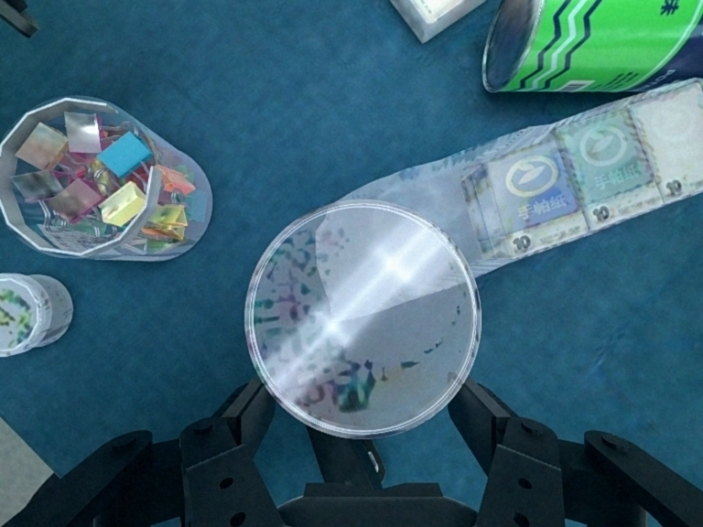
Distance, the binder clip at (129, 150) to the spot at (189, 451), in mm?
175 mm
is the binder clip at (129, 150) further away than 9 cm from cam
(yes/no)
yes
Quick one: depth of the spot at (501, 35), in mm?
185 mm
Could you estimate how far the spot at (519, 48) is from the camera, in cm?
16.5 cm
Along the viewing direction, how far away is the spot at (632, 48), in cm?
15.5 cm
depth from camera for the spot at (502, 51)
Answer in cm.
18.3 cm
